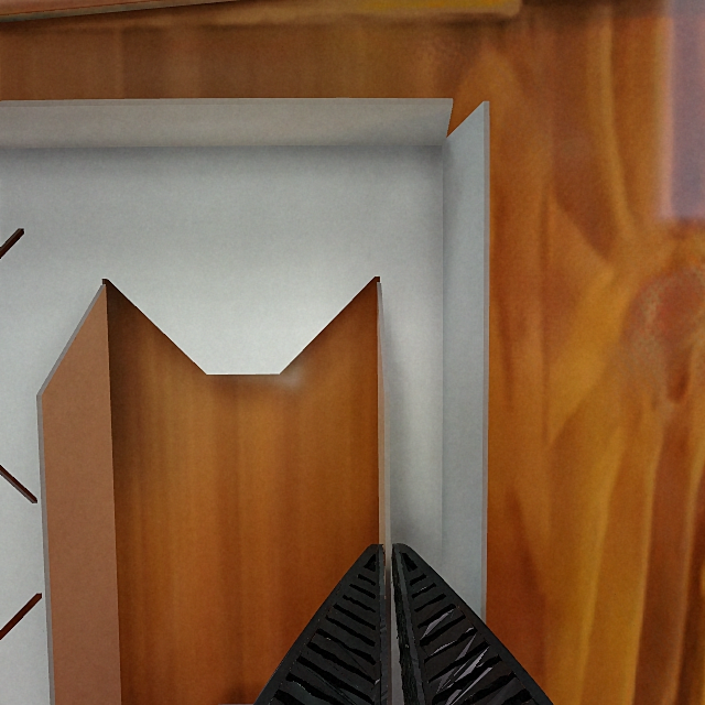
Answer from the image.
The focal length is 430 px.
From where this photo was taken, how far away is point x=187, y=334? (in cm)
13.3 cm

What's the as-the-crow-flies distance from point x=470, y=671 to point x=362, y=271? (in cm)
10.2 cm

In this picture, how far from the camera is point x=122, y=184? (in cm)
13.0 cm

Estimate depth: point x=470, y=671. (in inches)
3.2 in

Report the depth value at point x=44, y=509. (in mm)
106 mm

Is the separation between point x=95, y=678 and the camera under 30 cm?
yep

